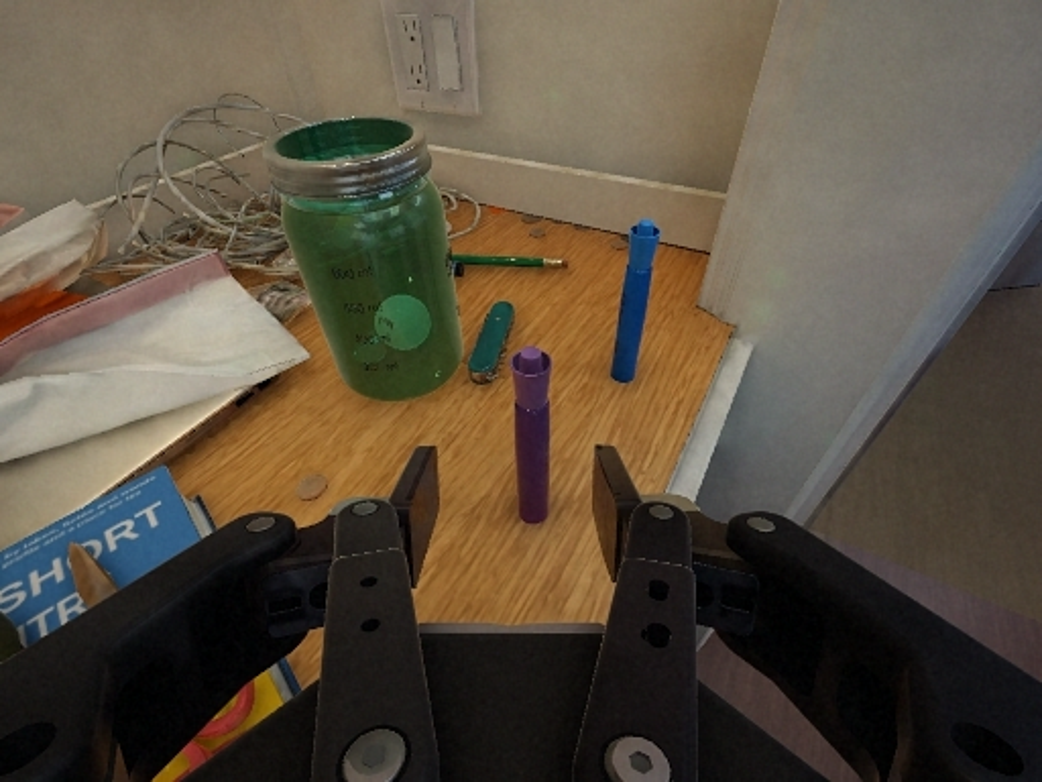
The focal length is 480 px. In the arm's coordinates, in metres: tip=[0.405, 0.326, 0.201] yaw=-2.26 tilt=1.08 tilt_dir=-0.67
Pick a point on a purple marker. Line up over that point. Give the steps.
Purple marker: pixel (536, 438)
Where the gripper would land: (525, 625)
Offset right in the image ≈ 0.007 m
Offset up in the image ≈ 0.056 m
Image right, in the arm's axes = (cos(yaw), sin(yaw)) = (cos(-2.26), sin(-2.26)) = (-0.636, -0.772)
Image up, in the arm's axes = (-sin(yaw), cos(yaw)) = (0.772, -0.636)
Move = offset right · image right + offset up · image up = 0.007 · (-0.636, -0.772) + 0.056 · (0.772, -0.636) = (0.039, -0.041) m
Target = tip + move = (0.405, 0.326) + (0.039, -0.041) = (0.444, 0.285) m
Distance to move = √(0.039² + (-0.041)²) = 0.057 m
Lined up to begin with (within 0.02 m)? 0.057 ≥ 0.02, so no
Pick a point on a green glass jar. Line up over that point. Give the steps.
Green glass jar: pixel (401, 318)
Where the gripper would land: (525, 625)
Offset right in the image ≈ -0.073 m
Offset up in the image ≈ 0.151 m
Image right, in the arm's axes = (cos(yaw), sin(yaw)) = (cos(-2.26), sin(-2.26)) = (-0.636, -0.772)
Image up, in the arm's axes = (-sin(yaw), cos(yaw)) = (0.772, -0.636)
Move = offset right · image right + offset up · image up = -0.073 · (-0.636, -0.772) + 0.151 · (0.772, -0.636) = (0.163, -0.040) m
Target = tip + move = (0.405, 0.326) + (0.163, -0.040) = (0.568, 0.286) m
Distance to move = √(0.163² + (-0.040)²) = 0.168 m
Lined up to begin with (within 0.02 m)? 0.168 ≥ 0.02, so no
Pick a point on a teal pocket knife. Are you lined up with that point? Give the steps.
Teal pocket knife: pixel (497, 326)
Where the gripper would land: (525, 625)
Offset right in the image ≈ -0.020 m
Offset up in the image ≈ 0.224 m
Image right, in the arm's axes = (cos(yaw), sin(yaw)) = (cos(-2.26), sin(-2.26)) = (-0.636, -0.772)
Image up, in the arm's axes = (-sin(yaw), cos(yaw)) = (0.772, -0.636)
Move = offset right · image right + offset up · image up = -0.020 · (-0.636, -0.772) + 0.224 · (0.772, -0.636) = (0.186, -0.127) m
Target = tip + move = (0.405, 0.326) + (0.186, -0.127) = (0.591, 0.199) m
Distance to move = √(0.186² + (-0.127)²) = 0.225 m
Lined up (within 0.02 m)? 0.225 ≥ 0.02, so no
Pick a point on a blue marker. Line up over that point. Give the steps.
Blue marker: pixel (623, 359)
Where the gripper would land: (525, 625)
Offset right in the image ≈ 0.072 m
Offset up in the image ≈ 0.172 m
Image right, in the arm's axes = (cos(yaw), sin(yaw)) = (cos(-2.26), sin(-2.26)) = (-0.636, -0.772)
Image up, in the arm's axes = (-sin(yaw), cos(yaw)) = (0.772, -0.636)
Move = offset right · image right + offset up · image up = 0.072 · (-0.636, -0.772) + 0.172 · (0.772, -0.636) = (0.087, -0.165) m
Target = tip + move = (0.405, 0.326) + (0.087, -0.165) = (0.492, 0.161) m
Distance to move = √(0.087² + (-0.165)²) = 0.187 m
Lined up to begin with (within 0.02 m)? 0.187 ≥ 0.02, so no
